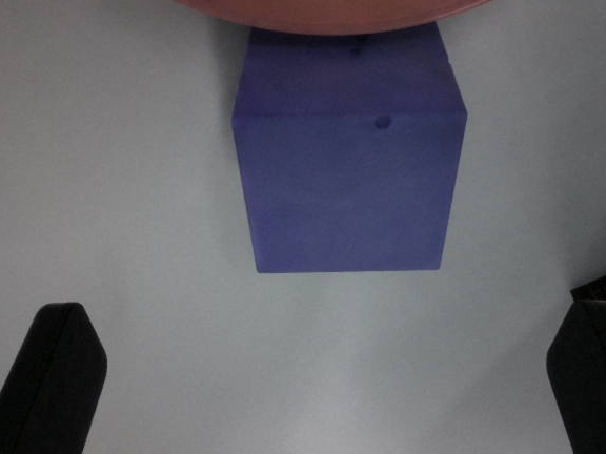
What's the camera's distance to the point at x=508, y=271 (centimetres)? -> 26.3 cm
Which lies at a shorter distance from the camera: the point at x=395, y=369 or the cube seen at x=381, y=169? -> the cube seen at x=381, y=169
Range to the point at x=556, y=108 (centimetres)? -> 19.9 cm
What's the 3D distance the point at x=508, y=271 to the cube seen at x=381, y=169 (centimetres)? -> 14.5 cm
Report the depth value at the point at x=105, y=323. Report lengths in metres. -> 0.299 m
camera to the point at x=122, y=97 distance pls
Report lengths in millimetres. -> 201 mm
